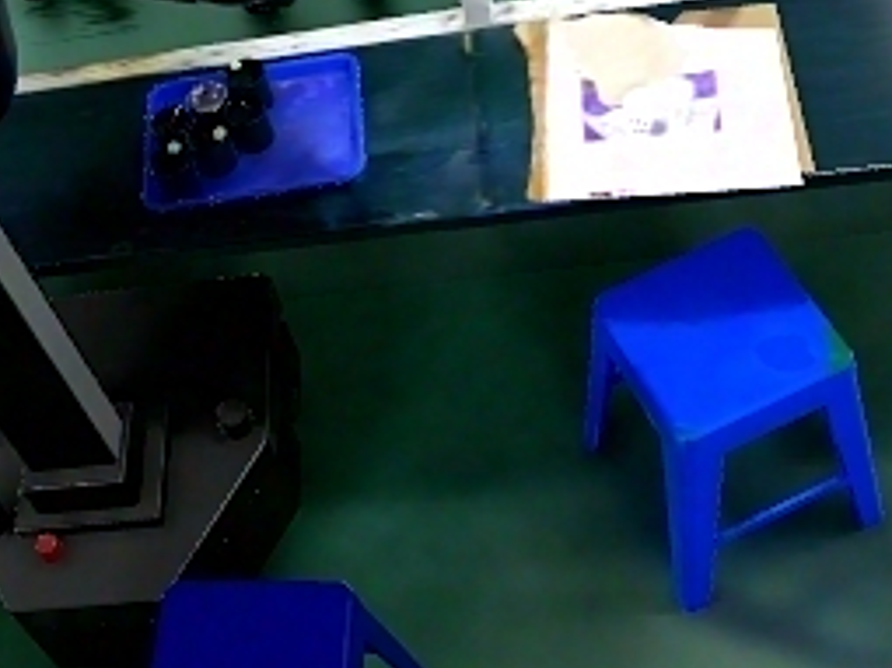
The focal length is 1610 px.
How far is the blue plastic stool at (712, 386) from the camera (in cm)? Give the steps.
Actual size ≈ 42.9 cm
Opposite edges: (655, 269), (776, 517)
Apparent size = √((776 - 655)² + (517 - 269)²) = 276 px
Distance from the camera = focal length · actual size / apparent size = 1610 · 42.9 / 276 = 250.2 cm
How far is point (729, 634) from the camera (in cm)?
255.0
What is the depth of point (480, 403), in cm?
291.4
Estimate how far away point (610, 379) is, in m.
2.68
